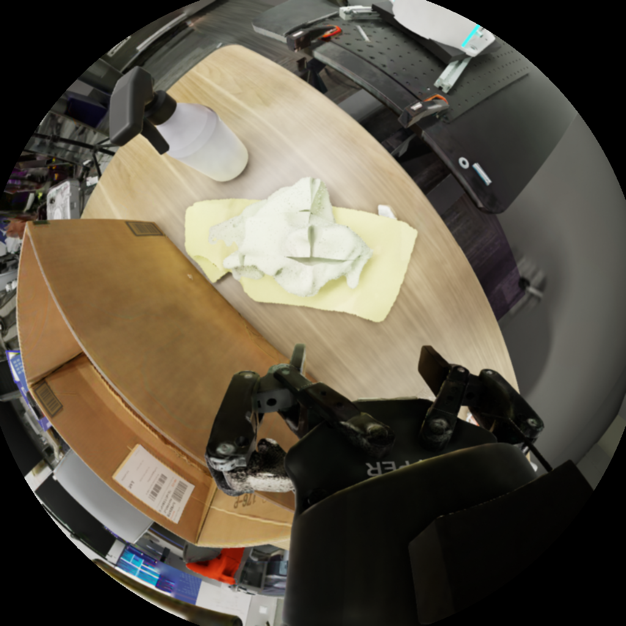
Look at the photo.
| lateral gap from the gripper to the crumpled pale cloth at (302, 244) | left: 5.4cm |
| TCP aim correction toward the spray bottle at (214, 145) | left: 15.8cm, up: 20.6cm |
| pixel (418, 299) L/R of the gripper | right |
